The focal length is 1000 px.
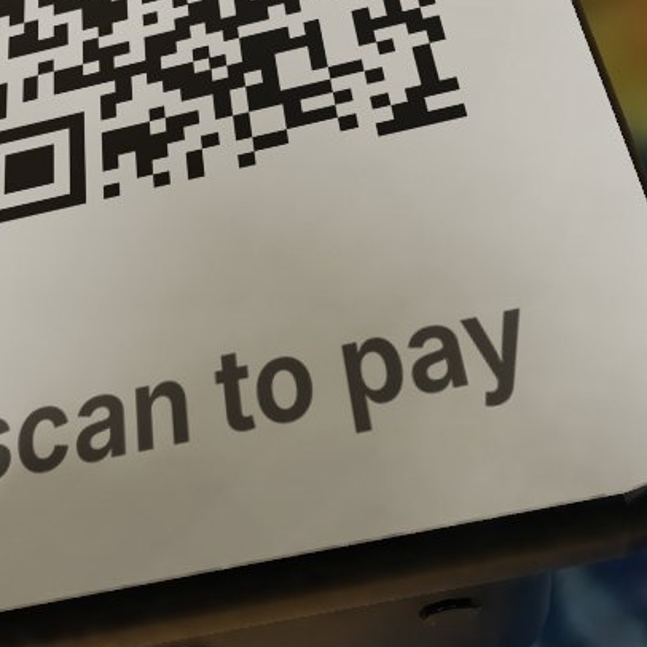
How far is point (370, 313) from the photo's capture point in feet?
0.362

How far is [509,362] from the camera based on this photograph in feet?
0.343

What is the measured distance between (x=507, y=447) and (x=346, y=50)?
5.8cm

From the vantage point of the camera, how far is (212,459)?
105 millimetres

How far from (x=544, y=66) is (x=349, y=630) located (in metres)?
0.074

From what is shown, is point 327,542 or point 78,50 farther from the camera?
point 78,50

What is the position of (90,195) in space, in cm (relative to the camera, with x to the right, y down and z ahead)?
(-2.9, -1.6, 12.6)

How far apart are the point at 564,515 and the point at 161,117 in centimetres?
7.1

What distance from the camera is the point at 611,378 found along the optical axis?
102mm

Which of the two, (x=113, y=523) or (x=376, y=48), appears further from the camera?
(x=376, y=48)

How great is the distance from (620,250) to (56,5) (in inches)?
3.44

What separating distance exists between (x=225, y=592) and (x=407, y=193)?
0.161 ft

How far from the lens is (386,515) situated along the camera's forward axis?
0.099 meters

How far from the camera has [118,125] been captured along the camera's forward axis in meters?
0.130

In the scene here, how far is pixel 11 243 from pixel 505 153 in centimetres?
6.1

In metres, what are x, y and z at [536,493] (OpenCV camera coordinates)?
(0.021, 0.016, 0.097)

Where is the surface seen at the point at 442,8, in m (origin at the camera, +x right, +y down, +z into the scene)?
(0.015, -0.041, 0.130)

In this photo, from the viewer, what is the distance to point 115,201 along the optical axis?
0.124 meters

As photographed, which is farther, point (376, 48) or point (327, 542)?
point (376, 48)

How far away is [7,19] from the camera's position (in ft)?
0.473

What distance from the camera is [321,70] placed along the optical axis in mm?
129
